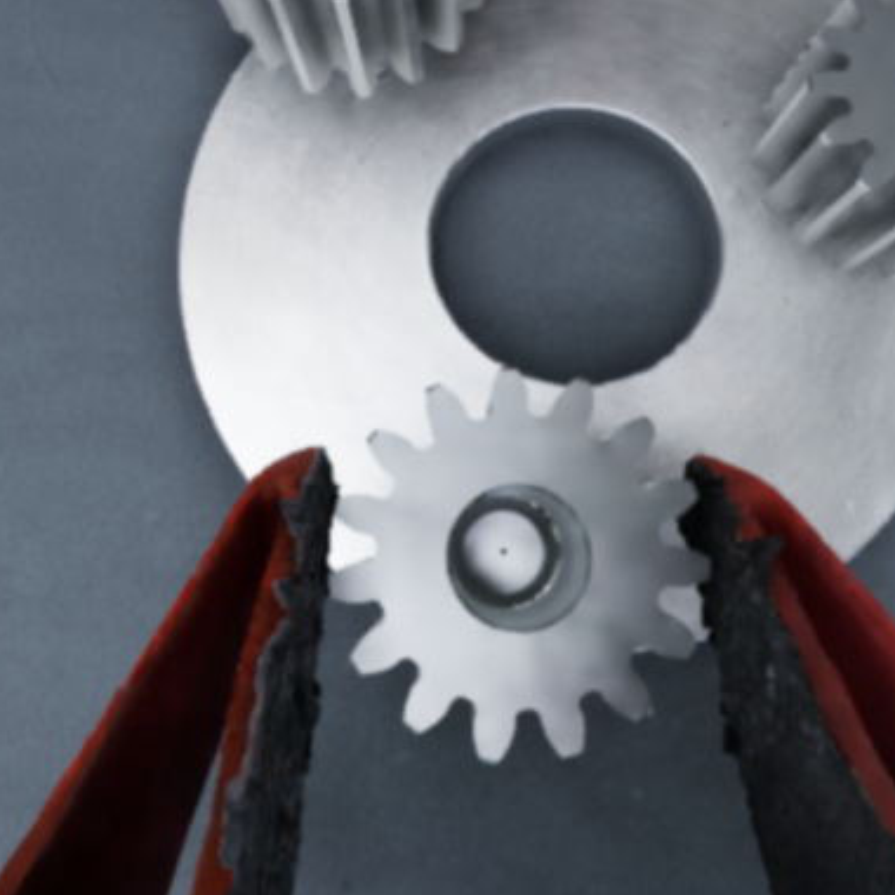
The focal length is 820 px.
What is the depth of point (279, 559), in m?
0.077
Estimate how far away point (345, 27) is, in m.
0.110
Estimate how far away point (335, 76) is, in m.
0.147
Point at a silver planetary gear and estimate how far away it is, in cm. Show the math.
Pixel: (568, 465)
Endpoints: (482, 419), (567, 760)
Size in the image = √((567 - 482)² + (760 - 419)²) = 351 px
True size ≈ 3.7 cm
Depth = focal length × true size / size in the image = 820 × 3.7 / 351 = 8.6 cm
